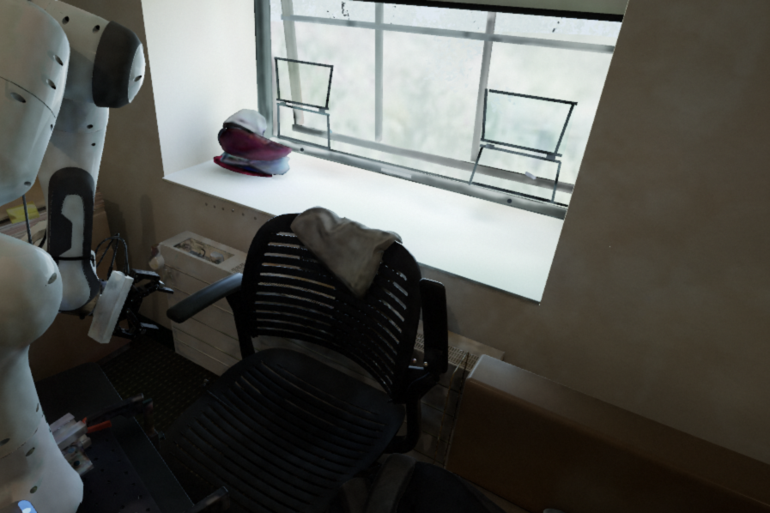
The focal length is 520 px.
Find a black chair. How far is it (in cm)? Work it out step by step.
Pixel: (290, 439)
Endpoints: (203, 288), (385, 453)
Apparent span = √((385 - 203)² + (453 - 288)²) = 246 px
True span ≈ 55.5 cm
Distance = focal length × true span / apparent span = 520 × 55.5 / 246 = 117.3 cm
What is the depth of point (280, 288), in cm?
126.9
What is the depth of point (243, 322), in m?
1.329
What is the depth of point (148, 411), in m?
0.855
